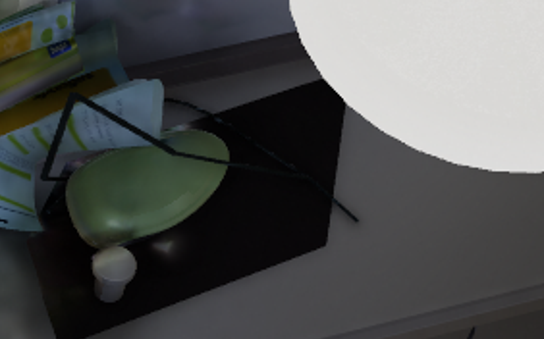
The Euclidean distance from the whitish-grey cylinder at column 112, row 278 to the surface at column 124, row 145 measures 19 centimeters.
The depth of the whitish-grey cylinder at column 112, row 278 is 391 centimeters.
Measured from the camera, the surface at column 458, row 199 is 418 centimeters away.
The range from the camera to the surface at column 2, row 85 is 395 centimeters.
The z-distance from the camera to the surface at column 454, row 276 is 410 centimeters.
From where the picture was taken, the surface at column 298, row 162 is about 417 centimeters away.
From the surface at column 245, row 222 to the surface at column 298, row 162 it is 14 centimeters.
